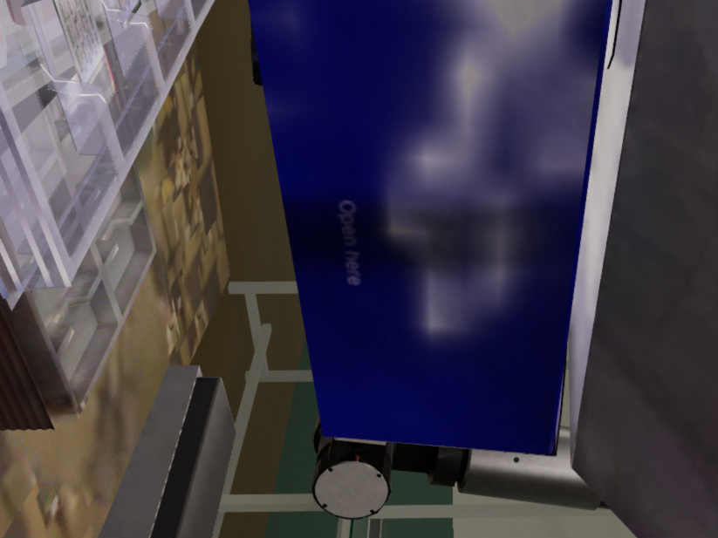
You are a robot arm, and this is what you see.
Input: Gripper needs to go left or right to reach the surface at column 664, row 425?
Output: right
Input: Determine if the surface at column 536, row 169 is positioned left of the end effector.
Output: nope
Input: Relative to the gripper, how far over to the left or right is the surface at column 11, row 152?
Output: left: 6.9 inches
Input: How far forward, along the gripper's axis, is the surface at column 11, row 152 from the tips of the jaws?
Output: 7.9 inches
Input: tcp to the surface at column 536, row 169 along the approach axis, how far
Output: 1.8 inches
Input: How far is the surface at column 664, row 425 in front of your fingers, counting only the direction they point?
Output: 0.9 inches
